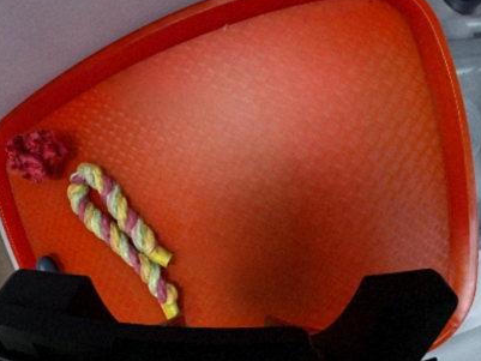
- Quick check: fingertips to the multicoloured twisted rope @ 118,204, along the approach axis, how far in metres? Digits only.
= 0.076
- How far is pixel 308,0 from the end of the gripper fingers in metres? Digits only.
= 0.207
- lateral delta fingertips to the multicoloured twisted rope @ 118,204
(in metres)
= left by 0.079
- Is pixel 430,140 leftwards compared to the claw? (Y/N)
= N
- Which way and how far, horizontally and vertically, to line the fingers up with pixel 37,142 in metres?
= left by 0.141, up by 0.086
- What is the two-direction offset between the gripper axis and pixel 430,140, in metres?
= right by 0.139, up by 0.093
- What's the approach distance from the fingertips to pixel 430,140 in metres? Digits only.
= 0.054
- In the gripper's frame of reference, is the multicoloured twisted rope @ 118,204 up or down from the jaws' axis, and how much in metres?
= up by 0.035
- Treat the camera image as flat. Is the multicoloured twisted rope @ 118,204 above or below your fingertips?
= above
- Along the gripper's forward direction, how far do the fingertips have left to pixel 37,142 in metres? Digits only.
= 0.078
